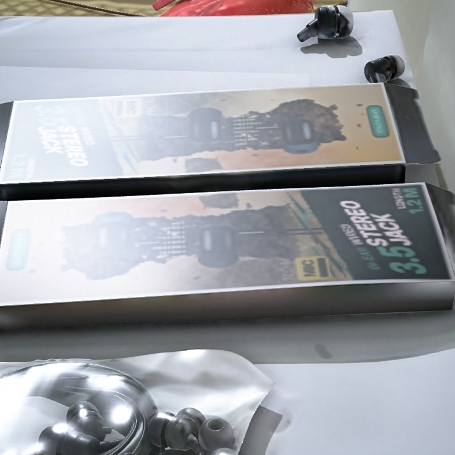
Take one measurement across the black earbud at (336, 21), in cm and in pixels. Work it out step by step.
Real span ≈ 2.5 cm
Edge pixels: (307, 24), (353, 20)
Span in the image = sqrt((353 - 307)^2 + (24 - 20)^2) = 46 px
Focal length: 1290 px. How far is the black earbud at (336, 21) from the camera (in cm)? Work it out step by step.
Distance from the camera = focal length * real span / span in the image = 1290 * 2.5 / 46 = 70.1 cm
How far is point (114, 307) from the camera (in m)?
0.502
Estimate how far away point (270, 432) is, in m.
0.462
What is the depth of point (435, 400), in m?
0.473
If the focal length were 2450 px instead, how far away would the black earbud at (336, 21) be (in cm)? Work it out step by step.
Distance from the camera = focal length * real span / span in the image = 2450 * 2.5 / 46 = 133.2 cm
